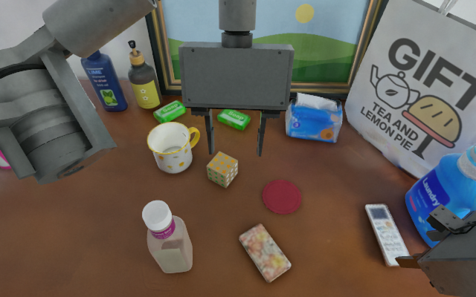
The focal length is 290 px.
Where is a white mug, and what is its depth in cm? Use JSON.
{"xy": [172, 142], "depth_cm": 74.6}
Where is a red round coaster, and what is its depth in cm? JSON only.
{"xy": [280, 203], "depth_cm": 65.6}
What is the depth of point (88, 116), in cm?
32.6
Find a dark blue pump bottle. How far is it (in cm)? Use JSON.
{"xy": [114, 102], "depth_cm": 81.2}
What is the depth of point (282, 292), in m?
0.542
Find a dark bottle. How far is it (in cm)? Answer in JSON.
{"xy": [142, 84], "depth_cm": 76.8}
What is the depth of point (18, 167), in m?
0.296
